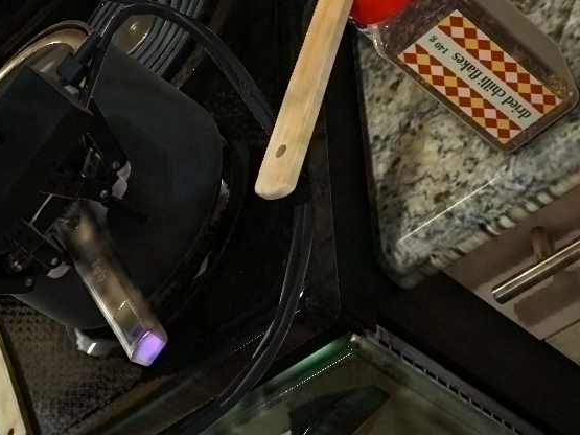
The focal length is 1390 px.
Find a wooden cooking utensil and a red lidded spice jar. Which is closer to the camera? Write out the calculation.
Wooden cooking utensil: at (281, 170), depth ≈ 68.4 cm
Red lidded spice jar: at (489, 90), depth ≈ 76.3 cm
Compare the depths: 68.4 < 76.3
Answer: wooden cooking utensil
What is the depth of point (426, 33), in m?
0.74
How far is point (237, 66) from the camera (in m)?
0.71
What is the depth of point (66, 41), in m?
0.89
